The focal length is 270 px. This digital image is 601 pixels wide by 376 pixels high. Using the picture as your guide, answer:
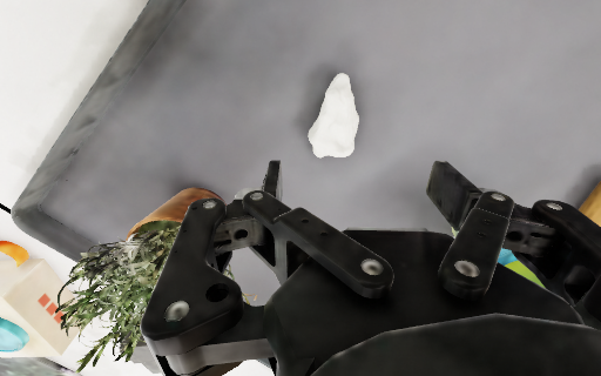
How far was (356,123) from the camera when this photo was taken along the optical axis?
0.237 meters

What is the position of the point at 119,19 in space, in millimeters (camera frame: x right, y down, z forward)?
(-145, -135, 217)

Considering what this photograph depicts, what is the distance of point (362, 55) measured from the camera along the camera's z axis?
8.80 inches

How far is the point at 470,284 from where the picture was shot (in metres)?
0.069

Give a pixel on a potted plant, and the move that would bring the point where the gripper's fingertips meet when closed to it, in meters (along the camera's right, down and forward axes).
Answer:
(163, 227), offset (-0.151, 0.048, 0.066)

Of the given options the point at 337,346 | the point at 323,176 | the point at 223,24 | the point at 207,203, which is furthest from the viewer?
the point at 323,176

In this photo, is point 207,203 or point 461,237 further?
point 207,203

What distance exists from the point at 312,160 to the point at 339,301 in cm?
21.1

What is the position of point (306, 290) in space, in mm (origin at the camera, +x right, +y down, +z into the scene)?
(2, 28, 74)

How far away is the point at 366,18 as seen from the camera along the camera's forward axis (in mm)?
210

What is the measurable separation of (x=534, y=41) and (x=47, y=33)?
39.5cm

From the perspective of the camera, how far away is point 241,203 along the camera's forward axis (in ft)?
0.388

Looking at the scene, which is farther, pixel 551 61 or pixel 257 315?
pixel 551 61

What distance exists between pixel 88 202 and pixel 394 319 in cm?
35.7

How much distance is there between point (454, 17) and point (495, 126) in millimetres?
107

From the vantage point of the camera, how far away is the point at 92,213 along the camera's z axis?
0.315 m

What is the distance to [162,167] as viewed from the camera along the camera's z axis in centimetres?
28.2

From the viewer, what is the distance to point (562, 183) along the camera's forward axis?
0.283 meters
